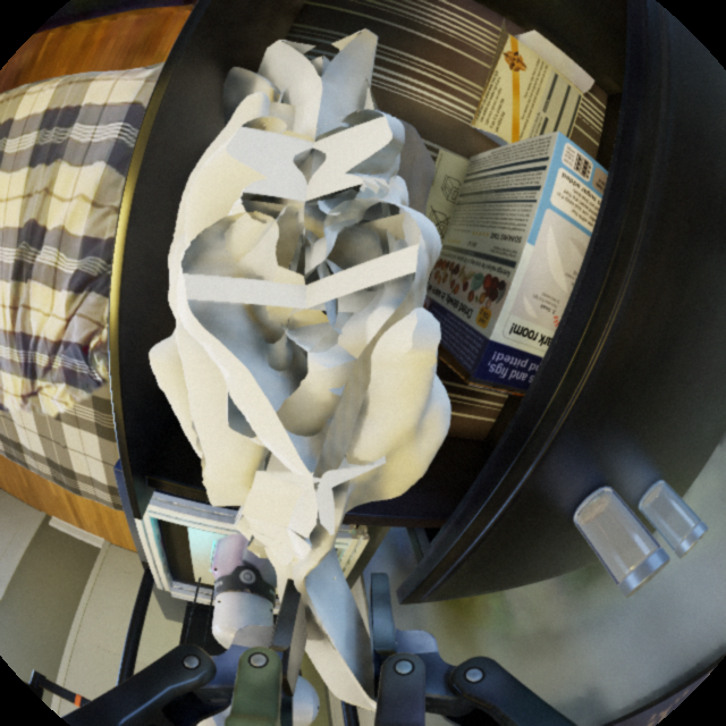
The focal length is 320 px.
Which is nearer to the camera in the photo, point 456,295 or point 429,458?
point 429,458

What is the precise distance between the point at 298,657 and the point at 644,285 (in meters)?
0.23

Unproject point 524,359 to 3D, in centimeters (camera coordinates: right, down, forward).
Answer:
(11.3, -0.3, 20.5)

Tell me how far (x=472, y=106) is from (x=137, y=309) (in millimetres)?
340

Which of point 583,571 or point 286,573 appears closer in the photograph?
point 286,573

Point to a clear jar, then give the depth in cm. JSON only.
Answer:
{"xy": [667, 513], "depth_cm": 19.9}

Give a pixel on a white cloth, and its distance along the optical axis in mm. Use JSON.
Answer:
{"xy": [321, 388], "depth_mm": 72}

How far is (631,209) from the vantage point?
113mm

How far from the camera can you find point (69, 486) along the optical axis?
78.9cm

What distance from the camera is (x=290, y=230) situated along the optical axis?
0.08m

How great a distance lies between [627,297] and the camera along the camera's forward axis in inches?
5.09

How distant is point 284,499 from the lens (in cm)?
6.9

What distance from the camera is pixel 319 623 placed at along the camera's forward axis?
82 mm

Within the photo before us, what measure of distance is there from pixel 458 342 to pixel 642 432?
0.573 ft

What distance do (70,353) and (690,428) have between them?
1.21 m

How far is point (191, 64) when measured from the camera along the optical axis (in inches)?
3.65

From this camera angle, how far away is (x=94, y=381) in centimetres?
66.2

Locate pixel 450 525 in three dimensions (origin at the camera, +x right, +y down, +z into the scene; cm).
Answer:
(6.5, 12.1, 21.1)

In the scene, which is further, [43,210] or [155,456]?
[43,210]
